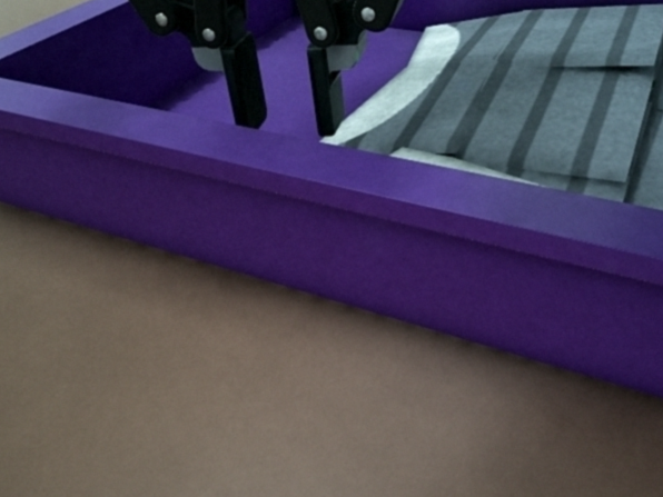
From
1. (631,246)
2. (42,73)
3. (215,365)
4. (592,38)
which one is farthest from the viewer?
(592,38)

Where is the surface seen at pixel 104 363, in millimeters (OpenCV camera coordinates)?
(-77, 39, 242)

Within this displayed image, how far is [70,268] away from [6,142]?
0.06 m

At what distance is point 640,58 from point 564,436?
0.20 m

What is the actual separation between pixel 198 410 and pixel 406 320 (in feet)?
0.25

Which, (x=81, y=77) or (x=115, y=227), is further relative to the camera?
(x=81, y=77)

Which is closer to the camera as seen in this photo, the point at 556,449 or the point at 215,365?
the point at 556,449

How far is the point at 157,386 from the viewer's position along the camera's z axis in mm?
231

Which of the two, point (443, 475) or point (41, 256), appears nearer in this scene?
point (443, 475)

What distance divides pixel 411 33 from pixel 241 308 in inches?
10.79

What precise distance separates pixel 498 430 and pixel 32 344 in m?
0.16

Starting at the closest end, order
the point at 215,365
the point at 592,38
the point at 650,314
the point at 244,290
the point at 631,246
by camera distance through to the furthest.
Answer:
the point at 631,246, the point at 650,314, the point at 215,365, the point at 244,290, the point at 592,38

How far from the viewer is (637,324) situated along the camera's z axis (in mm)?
199

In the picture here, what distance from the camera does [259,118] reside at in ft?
0.98

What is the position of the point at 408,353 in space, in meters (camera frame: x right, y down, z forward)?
(0.026, 0.035, 0.235)

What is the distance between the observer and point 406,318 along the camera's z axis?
0.802 feet

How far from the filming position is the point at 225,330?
0.25m

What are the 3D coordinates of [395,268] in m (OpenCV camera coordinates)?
(0.021, 0.007, 0.233)

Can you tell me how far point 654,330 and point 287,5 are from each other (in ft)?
1.24

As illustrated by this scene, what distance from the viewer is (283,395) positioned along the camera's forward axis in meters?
0.22

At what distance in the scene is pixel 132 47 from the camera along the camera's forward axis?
0.38m

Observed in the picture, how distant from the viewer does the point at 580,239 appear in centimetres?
17.7

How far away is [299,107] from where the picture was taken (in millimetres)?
383
